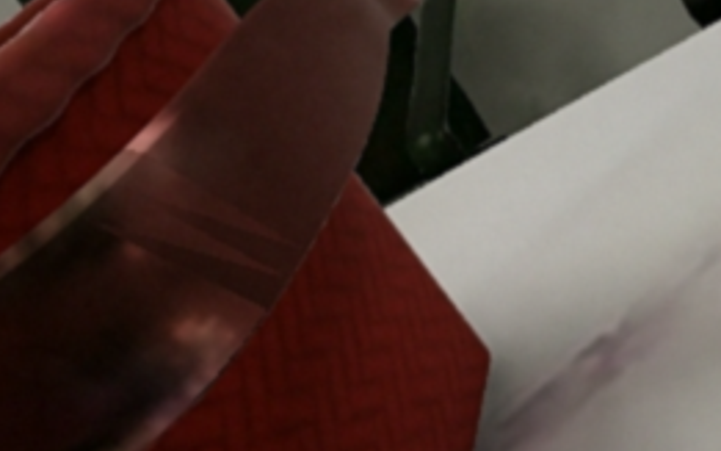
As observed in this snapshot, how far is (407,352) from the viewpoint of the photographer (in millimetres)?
254

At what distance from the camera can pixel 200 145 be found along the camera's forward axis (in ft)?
0.269

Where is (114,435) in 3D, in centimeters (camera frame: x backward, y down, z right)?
(-8.2, 1.8, -2.0)

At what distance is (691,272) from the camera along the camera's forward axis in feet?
0.880

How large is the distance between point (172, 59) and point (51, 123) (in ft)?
0.133

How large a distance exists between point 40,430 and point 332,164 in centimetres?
3.7

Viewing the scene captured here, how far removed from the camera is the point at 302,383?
0.210 meters

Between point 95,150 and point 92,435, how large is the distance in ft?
0.333

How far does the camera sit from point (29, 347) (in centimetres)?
7.7

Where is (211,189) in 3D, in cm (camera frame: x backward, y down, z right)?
(-8.3, -0.3, -1.3)

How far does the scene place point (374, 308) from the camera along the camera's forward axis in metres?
0.245

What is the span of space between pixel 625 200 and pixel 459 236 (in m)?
0.082

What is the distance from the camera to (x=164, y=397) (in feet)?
0.270

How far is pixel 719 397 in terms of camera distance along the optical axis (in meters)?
0.228

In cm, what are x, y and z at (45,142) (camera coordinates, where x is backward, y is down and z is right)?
(-16.6, -1.4, -5.3)

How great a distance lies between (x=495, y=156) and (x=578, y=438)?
0.183 metres

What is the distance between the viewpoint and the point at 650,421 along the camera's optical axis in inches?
9.39

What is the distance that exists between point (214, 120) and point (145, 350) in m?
0.020
